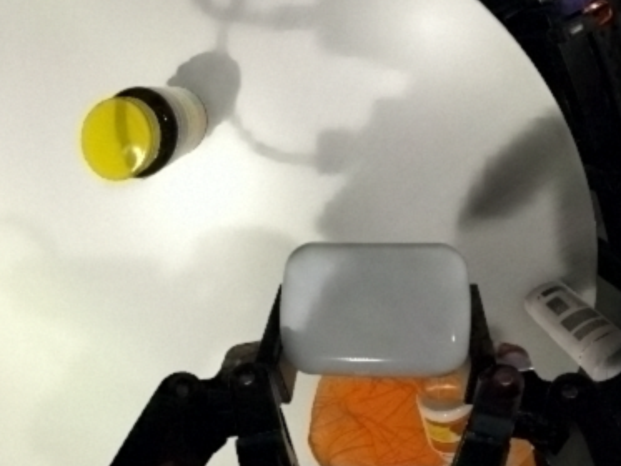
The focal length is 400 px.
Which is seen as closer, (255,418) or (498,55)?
(255,418)

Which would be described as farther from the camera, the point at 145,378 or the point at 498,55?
the point at 145,378

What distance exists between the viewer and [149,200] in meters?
0.294

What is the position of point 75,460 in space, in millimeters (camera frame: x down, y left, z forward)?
(280, 313, 398)

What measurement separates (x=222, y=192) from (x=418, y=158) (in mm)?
149

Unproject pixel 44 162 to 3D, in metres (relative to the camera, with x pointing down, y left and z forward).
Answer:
(-0.055, 0.222, 0.279)

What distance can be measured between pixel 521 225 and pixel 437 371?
258 millimetres

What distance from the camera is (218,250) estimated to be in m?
0.309

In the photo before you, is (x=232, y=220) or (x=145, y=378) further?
(x=145, y=378)

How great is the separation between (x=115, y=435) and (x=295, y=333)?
0.397 metres

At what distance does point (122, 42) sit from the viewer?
25.2 centimetres

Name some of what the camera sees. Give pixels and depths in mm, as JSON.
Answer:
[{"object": "small container", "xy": [327, 300], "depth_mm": 113}, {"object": "white bottle", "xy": [573, 322], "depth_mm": 272}]

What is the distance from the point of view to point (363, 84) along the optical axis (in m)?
0.270

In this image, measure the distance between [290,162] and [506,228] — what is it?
0.621 feet

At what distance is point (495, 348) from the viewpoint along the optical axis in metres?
0.107

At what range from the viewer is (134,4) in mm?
243

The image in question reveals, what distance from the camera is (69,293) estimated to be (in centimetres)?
31.8

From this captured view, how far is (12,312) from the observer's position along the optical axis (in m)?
0.324
